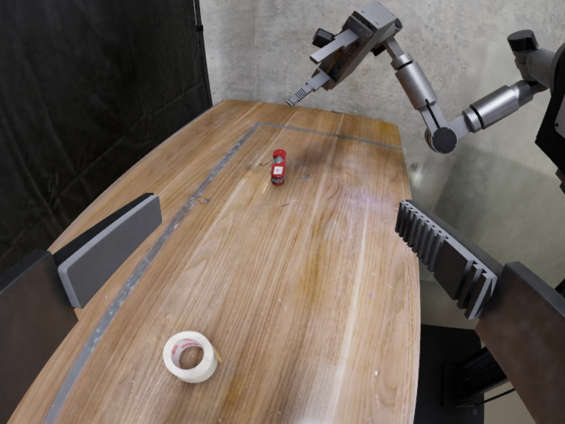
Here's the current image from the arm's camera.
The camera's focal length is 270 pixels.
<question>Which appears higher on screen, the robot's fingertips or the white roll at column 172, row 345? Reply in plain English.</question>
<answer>The robot's fingertips are higher in the picture.</answer>
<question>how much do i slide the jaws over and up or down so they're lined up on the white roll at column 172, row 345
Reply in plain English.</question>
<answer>To aim the arm at the white roll, jog it 139 millimeters to the left and 228 millimeters down.</answer>
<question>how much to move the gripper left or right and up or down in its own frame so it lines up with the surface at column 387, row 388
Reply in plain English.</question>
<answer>The sideways and vertical offset from the gripper's axis to the surface at column 387, row 388 is 139 millimeters to the right and 281 millimeters down.</answer>
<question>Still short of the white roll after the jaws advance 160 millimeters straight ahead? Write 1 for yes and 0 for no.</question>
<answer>0</answer>
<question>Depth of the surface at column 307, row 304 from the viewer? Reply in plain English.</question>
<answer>As far as I can tell, the surface at column 307, row 304 is 378 millimeters from the camera.</answer>
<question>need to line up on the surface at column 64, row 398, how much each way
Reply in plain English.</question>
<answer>The gripper is lined up with the surface at column 64, row 398 once it moves 312 millimeters to the left and 294 millimeters down.</answer>
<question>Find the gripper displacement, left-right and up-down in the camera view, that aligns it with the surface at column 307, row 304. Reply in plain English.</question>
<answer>The lateral and vertical move bringing the gripper in line with the surface at column 307, row 304 is 39 millimeters to the right and 228 millimeters down.</answer>
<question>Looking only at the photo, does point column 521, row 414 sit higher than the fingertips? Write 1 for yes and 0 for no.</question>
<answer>0.</answer>
